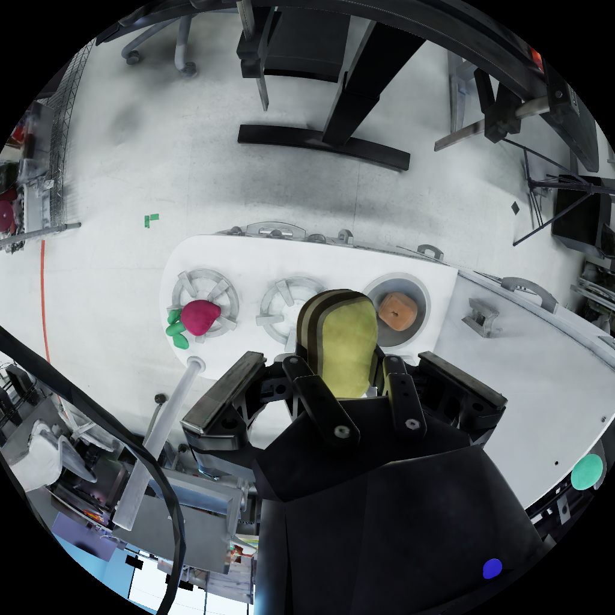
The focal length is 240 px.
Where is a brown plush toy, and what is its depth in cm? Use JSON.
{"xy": [393, 312], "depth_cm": 44.0}
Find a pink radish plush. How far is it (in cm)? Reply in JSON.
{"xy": [202, 312], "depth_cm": 35.9}
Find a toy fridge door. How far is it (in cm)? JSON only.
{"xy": [568, 324], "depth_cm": 17.1}
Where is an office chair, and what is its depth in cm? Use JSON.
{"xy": [188, 68], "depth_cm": 46.1}
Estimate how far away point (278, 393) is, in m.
0.118
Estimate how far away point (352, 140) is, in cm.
64.7
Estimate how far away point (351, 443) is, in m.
0.064
